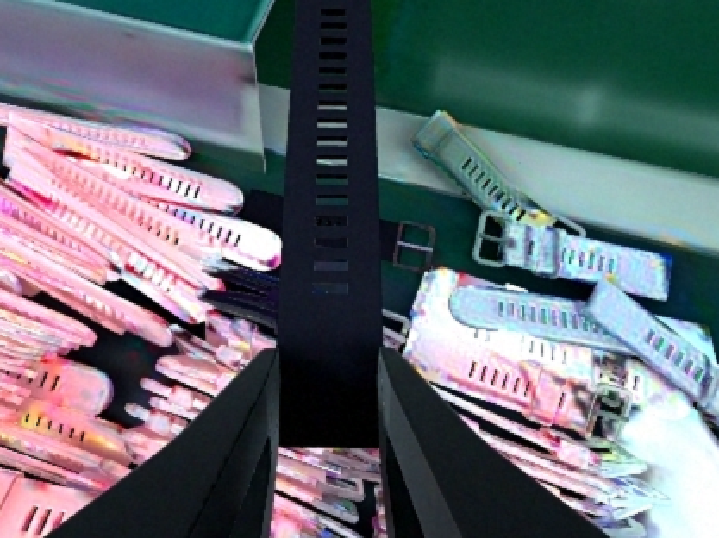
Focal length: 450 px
- How far to the left or right of where the gripper is pointing is the long pink strap seen at (28, 183)? (Unit: m) Roughly is fine. Format: JSON Positive means right.
- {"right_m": -0.14}
- Determine whether the blue-grey strap seen at (462, 304) is positioned to the right of the gripper in the frame. Format: JSON
- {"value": true}
- The pale pink straps seen at (437, 337), relative to the gripper: left side or right side? Format: JSON
- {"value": "right"}
- How far back from the lens is the long pink strap seen at (28, 183)? (Unit: m) Roughly is fine. Format: JSON
- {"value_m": 0.21}
